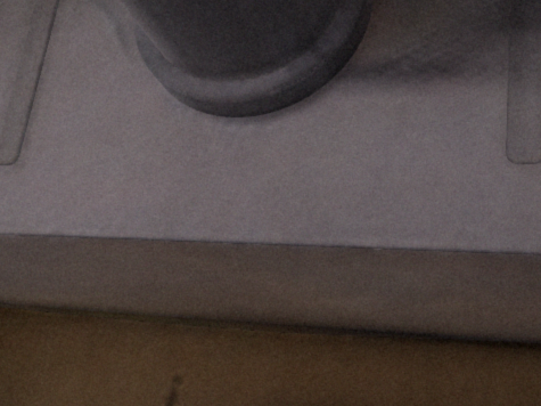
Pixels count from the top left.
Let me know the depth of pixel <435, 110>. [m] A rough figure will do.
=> 0.13 m
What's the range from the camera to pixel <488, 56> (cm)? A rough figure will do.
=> 13 cm
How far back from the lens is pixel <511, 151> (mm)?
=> 120 mm
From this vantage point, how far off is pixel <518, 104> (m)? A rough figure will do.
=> 0.12 m
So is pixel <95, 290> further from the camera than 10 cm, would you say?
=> Yes
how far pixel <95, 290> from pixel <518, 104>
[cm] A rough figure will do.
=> 14 cm
